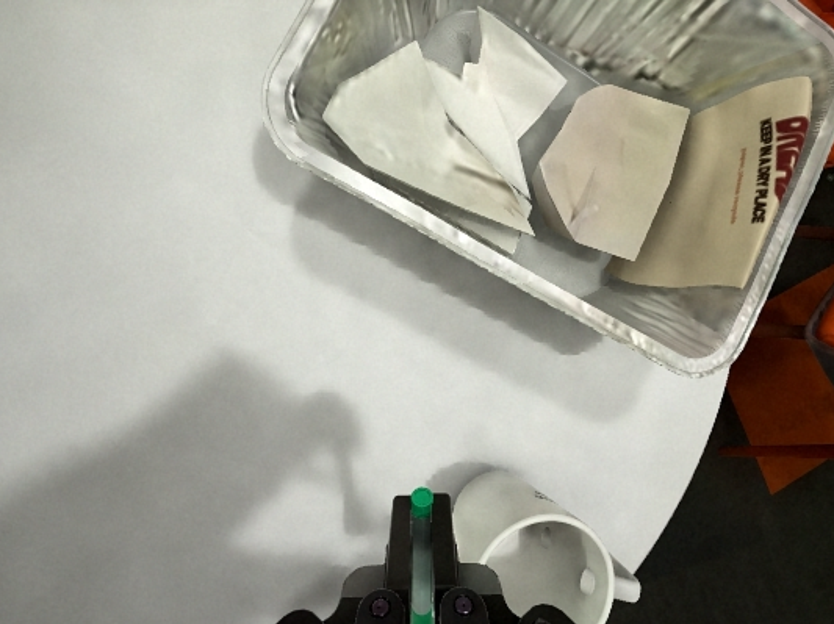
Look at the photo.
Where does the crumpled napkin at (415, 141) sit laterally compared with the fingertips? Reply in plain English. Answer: The horizontal offset in the image from the tool tip to the crumpled napkin at (415, 141) is 0.4 cm to the left.
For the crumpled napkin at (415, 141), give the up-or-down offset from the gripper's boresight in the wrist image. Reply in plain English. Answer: The up/down offset of the crumpled napkin at (415, 141) from the tool axis, in the tool frame, is 16.1 cm up.
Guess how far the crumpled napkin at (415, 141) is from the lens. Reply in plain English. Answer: The distance between the lens and the crumpled napkin at (415, 141) is 23.6 cm.
